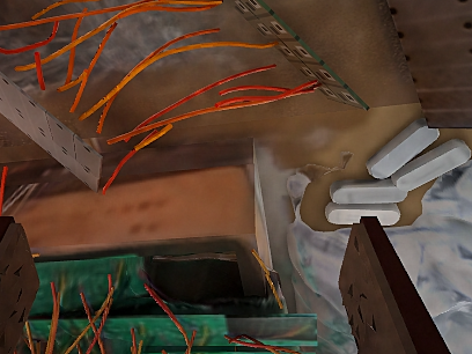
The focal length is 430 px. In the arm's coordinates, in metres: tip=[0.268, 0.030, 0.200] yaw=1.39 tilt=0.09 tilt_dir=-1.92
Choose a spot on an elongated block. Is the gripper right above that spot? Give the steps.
Elongated block: at (419, 131)
Going straight down, the gripper lands at: (227, 7)
Error right in the picture: about 0.137 m
Error up in the picture: about -0.082 m
Picture right, in the arm's axes = (cos(yaw), sin(yaw)) = (cos(1.39), sin(1.39)) = (0.180, 0.984)
Picture up, in the arm's axes = (-sin(yaw), cos(yaw)) = (-0.984, 0.180)
Move = error right * picture right + error up * picture up = 0.137 * (0.180, 0.984) + (-0.082) * (-0.984, 0.180) = (0.105, 0.120) m
New position = tip + move = (0.268, 0.030) + (0.105, 0.120) = (0.373, 0.150) m
Length of the move = sqrt(0.105^2 + 0.120^2) = 0.159 m
Lined up (within 0.02 m)? 0.159 >= 0.02, so no
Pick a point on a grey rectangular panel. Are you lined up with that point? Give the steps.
Grey rectangular panel: at (91, 160)
Going straight down, the gripper lands at: (227, 7)
Error right in the picture: about -0.056 m
Error up in the picture: about -0.039 m
Picture right, in the arm's axes = (cos(yaw), sin(yaw)) = (cos(1.39), sin(1.39)) = (0.180, 0.984)
Picture up, in the arm's axes = (-sin(yaw), cos(yaw)) = (-0.984, 0.180)
Move = error right * picture right + error up * picture up = -0.056 * (0.180, 0.984) + (-0.039) * (-0.984, 0.180) = (0.028, -0.062) m
New position = tip + move = (0.268, 0.030) + (0.028, -0.062) = (0.296, -0.032) m
Length of the move = sqrt(0.028^2 + (-0.062)^2) = 0.068 m
Lined up (within 0.02 m)? 0.068 >= 0.02, so no
